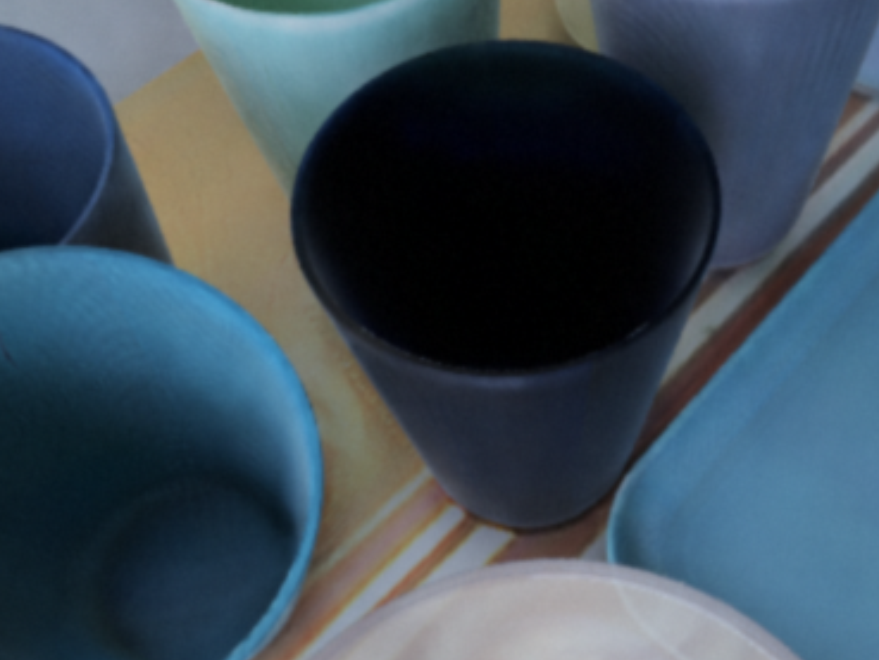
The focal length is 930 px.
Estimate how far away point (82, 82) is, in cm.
18.9
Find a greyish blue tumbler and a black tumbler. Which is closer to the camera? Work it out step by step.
Greyish blue tumbler: at (727, 5), depth ≈ 19.7 cm
Black tumbler: at (463, 194), depth ≈ 21.7 cm
Compare the depths: 19.7 < 21.7
Closer to the camera: greyish blue tumbler
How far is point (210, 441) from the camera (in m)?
0.229
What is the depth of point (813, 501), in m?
0.254
